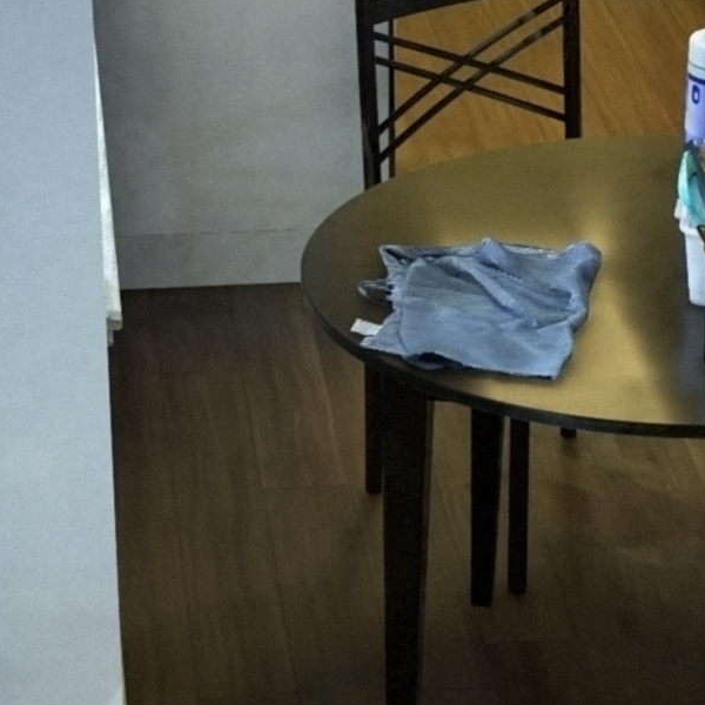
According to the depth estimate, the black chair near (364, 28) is 5.2 meters from the camera.
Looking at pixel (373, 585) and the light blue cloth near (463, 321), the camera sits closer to the light blue cloth near (463, 321).
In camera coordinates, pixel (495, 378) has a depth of 4.1 meters.
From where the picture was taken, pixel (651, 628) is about 5.0 meters away.
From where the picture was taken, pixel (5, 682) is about 3.8 meters away.
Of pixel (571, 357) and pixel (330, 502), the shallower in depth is pixel (571, 357).
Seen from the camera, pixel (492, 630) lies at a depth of 5.0 meters.
